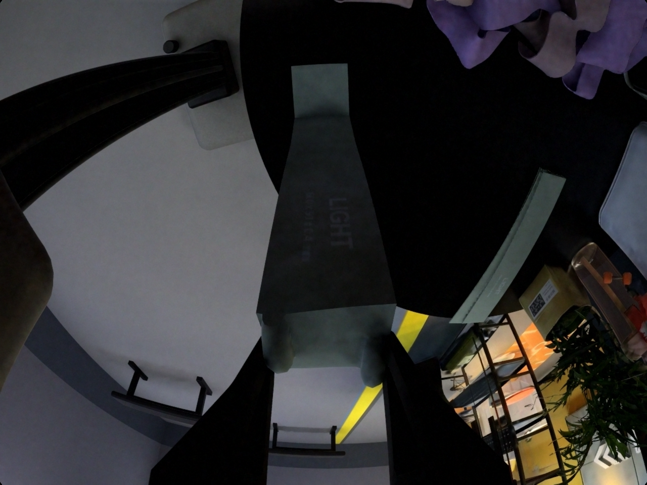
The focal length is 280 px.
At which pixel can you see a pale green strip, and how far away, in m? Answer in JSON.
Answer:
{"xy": [316, 226], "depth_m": 0.129}

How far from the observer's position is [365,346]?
0.108m

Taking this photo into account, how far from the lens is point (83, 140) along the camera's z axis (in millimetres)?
190

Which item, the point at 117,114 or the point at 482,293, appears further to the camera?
the point at 482,293

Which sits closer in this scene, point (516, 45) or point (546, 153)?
point (516, 45)

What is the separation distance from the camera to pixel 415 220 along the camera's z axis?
32.1 cm

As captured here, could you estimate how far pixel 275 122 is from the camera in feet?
0.821

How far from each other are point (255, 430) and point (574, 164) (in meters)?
0.444

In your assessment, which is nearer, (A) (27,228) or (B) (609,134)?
(A) (27,228)

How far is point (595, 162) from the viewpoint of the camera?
25.0 cm

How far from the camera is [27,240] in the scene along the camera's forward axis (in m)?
0.068

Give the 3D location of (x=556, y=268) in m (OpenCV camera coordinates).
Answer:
(0.402, 0.044, 0.358)

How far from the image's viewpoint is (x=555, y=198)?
0.909 ft

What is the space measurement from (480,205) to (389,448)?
0.993ft

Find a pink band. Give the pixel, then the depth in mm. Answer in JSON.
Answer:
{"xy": [557, 52], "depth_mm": 141}

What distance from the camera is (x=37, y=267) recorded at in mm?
72

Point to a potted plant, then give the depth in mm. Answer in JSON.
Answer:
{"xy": [558, 307], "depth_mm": 317}

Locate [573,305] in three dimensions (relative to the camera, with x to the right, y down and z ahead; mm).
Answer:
(384, 96, 295)

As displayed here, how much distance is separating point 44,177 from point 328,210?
0.244 metres

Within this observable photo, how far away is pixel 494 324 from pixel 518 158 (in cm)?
164.3
